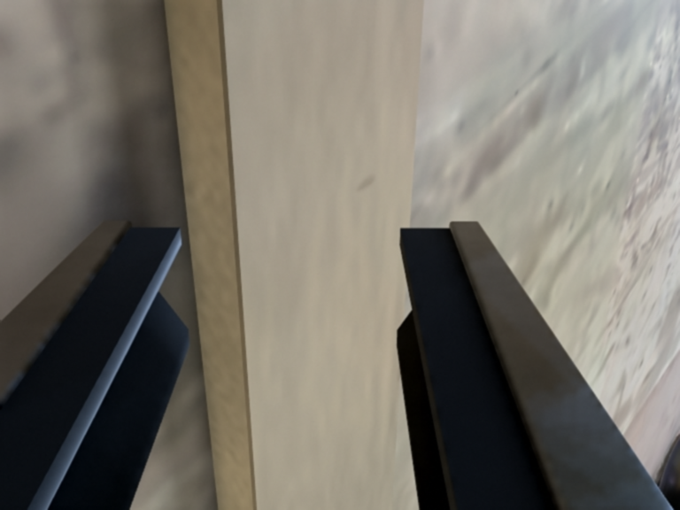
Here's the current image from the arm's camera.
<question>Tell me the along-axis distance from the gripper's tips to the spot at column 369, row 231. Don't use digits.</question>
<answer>Fifty-six millimetres.</answer>
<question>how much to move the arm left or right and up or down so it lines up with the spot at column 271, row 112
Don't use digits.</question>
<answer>Five millimetres to the left, twenty-two millimetres up.</answer>
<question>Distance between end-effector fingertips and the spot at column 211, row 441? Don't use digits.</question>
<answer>Seventy-four millimetres.</answer>
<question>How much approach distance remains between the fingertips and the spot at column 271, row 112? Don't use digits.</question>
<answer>Twenty-seven millimetres.</answer>
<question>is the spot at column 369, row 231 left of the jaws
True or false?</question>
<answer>False.</answer>
